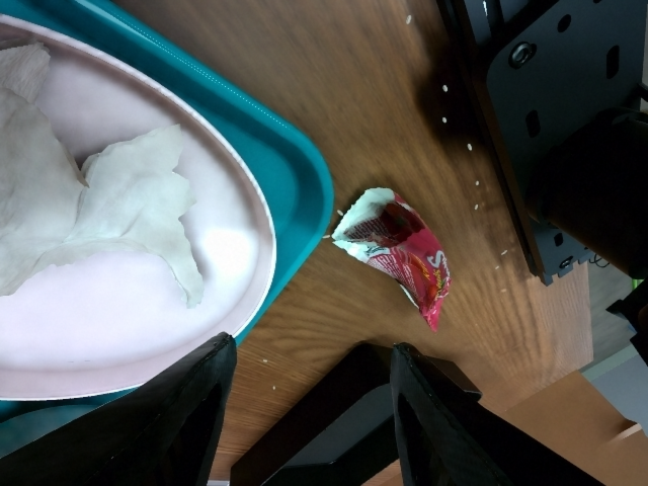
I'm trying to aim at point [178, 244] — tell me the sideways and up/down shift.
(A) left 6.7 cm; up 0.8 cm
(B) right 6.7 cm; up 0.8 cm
(A)
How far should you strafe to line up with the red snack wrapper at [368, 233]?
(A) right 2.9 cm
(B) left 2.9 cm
(A)
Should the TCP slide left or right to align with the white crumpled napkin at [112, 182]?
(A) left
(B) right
(A)
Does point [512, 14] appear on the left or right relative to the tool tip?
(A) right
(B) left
(A)
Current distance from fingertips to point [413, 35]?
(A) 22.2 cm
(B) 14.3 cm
(B)
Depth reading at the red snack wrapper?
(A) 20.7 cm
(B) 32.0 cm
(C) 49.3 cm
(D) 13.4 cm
(A)
